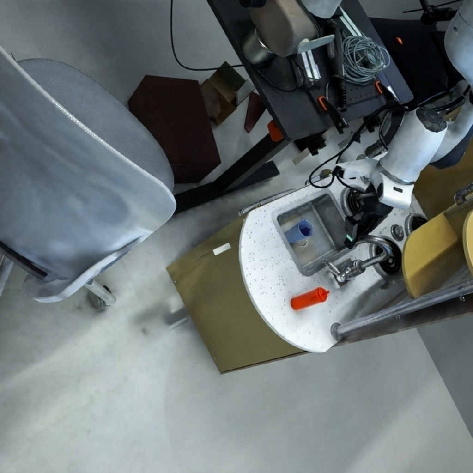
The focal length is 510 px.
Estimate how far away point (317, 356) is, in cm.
193.4
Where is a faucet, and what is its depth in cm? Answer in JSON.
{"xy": [363, 239], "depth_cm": 118.7}
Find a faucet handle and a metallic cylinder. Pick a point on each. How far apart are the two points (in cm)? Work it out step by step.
Faucet handle: pixel (329, 264), depth ≈ 128.9 cm
Metallic cylinder: pixel (256, 55), depth ≈ 121.2 cm
Difference in the image plane ≈ 53.4 cm
Depth difference = 128.9 − 121.2 = 7.7 cm
Distance = √(difference in the image plane² + depth difference²) = √(53.4² + 7.7²) = 54.0 cm
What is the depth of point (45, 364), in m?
1.413
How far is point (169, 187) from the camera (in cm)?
128.1
